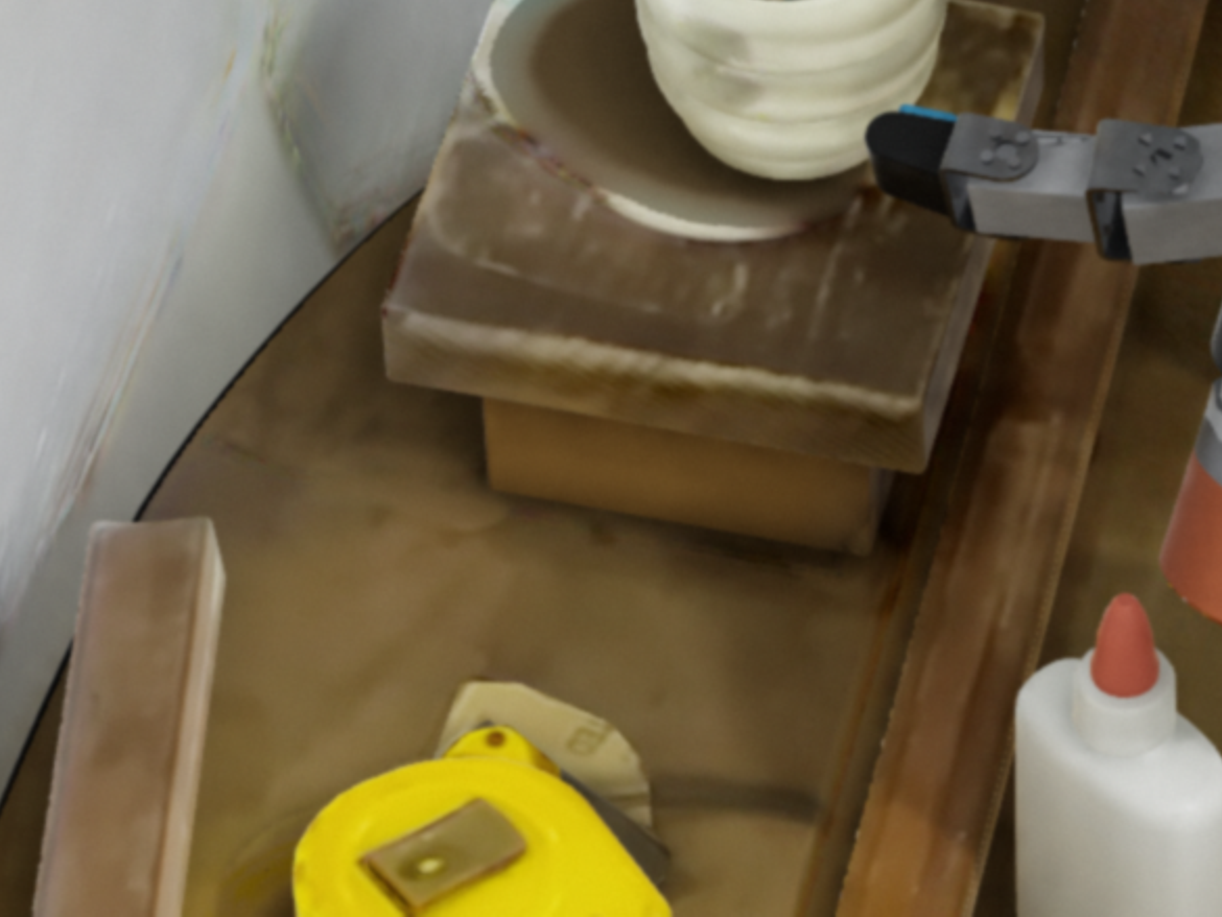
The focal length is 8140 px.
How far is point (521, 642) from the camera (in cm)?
237.1
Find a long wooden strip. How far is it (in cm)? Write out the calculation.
Position in the image: (147, 627)
Opposite edges: (62, 708), (206, 728)
Span in the image = √((206 - 62)² + (728 - 708)²) = 145 px
Actual span ≈ 4.3 cm
Depth = focal length · actual span / span in the image = 8140 · 4.3 / 145 = 241.4 cm
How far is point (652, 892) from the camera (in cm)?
224.6
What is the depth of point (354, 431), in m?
2.432
